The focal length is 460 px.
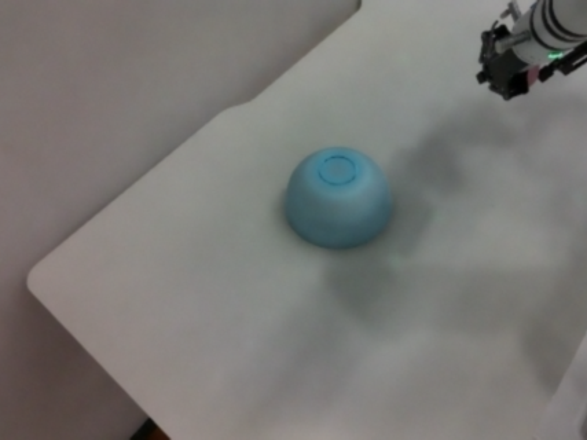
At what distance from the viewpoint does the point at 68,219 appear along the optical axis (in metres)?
0.64

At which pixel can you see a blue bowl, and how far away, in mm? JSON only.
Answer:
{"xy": [320, 204], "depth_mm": 580}

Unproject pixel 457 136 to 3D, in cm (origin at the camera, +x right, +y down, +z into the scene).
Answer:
(24.8, -12.6, 71.0)

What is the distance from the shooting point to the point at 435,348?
0.53 m

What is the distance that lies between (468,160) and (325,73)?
292 millimetres

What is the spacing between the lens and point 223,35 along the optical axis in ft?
2.28

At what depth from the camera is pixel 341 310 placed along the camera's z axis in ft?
1.86

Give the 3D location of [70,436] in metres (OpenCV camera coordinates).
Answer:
(-0.445, 0.432, 0.918)

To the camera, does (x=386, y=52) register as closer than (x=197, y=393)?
No

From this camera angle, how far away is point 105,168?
2.112 ft

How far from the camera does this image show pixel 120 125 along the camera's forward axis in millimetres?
627

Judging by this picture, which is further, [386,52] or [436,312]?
[386,52]

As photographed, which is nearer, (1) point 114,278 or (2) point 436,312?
(2) point 436,312

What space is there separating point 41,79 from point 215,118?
29.9 cm

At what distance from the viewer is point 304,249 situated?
2.023 feet

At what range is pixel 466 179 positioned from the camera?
0.66 m

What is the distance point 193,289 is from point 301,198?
0.18 m

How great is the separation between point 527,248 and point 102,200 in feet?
1.91
